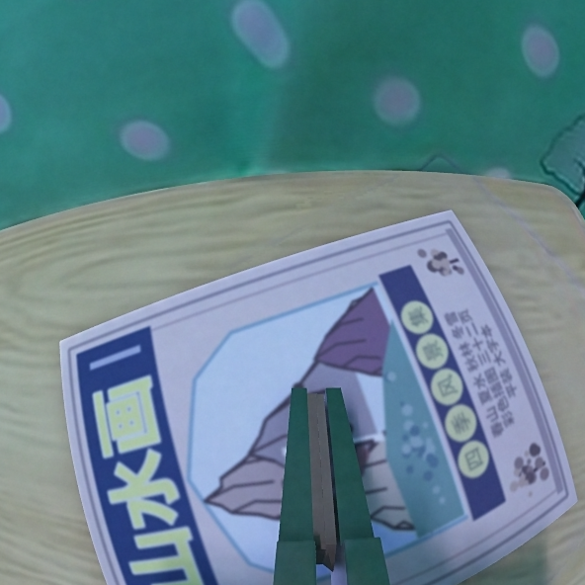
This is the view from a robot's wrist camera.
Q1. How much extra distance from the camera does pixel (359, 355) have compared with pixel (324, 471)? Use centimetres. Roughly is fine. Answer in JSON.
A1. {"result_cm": 6}

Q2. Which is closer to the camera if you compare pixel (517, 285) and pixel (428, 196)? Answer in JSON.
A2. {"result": "pixel (517, 285)"}

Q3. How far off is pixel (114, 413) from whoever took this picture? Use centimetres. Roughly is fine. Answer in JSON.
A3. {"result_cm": 12}

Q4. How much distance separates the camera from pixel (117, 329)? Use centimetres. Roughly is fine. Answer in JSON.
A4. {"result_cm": 14}

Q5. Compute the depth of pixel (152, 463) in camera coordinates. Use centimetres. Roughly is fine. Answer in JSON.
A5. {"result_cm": 11}

